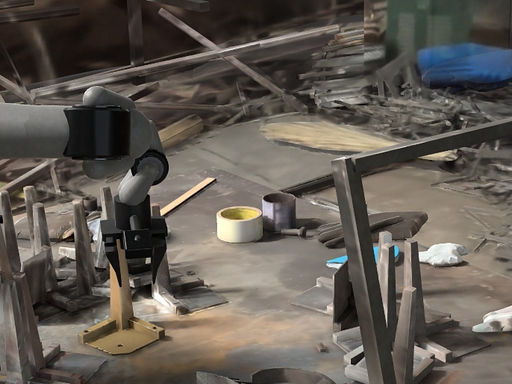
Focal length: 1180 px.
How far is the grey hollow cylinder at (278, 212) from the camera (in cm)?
267.2
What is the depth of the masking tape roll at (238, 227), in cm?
264.8
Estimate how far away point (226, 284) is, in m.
2.411
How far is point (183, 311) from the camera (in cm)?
227.3
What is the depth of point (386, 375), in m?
1.689
